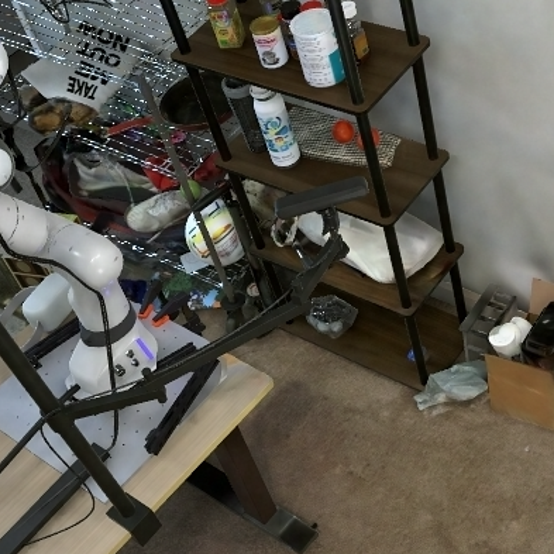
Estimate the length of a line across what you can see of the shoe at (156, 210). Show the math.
Actual size ≈ 10.9 cm
Endpoints: (149, 198), (166, 228)
Size in the image = sqrt((166 - 149)^2 + (228 - 198)^2) = 34 px
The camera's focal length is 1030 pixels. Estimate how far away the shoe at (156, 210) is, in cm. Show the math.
Distance = focal length * actual size / size in the image = 1030 * 10.9 / 34 = 330.2 cm
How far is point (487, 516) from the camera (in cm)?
278.9
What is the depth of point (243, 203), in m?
2.921
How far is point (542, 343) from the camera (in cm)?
279.2
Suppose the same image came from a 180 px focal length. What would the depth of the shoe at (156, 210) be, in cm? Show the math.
Distance = focal length * actual size / size in the image = 180 * 10.9 / 34 = 57.7 cm
